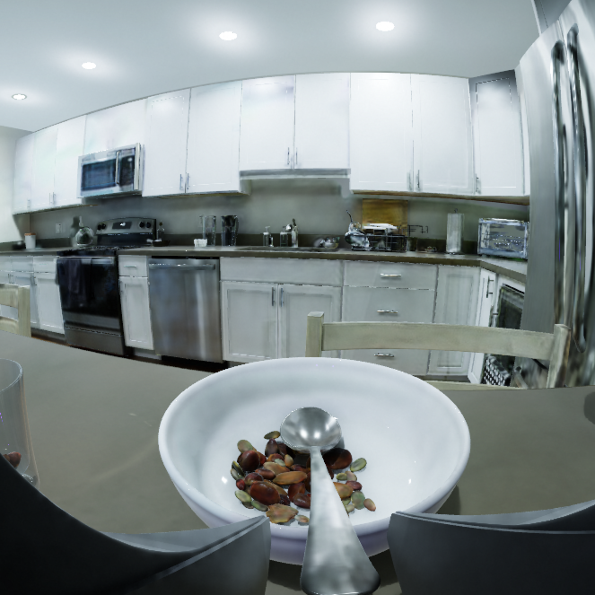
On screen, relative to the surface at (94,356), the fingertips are lower.
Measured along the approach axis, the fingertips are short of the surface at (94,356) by 317 mm.
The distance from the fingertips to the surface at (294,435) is 135 mm.
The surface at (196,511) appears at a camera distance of 115 mm.
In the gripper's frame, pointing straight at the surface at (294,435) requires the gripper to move down.
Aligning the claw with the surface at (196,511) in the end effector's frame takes 51 mm left and 25 mm down.
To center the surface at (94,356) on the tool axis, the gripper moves 292 mm left and 79 mm down.
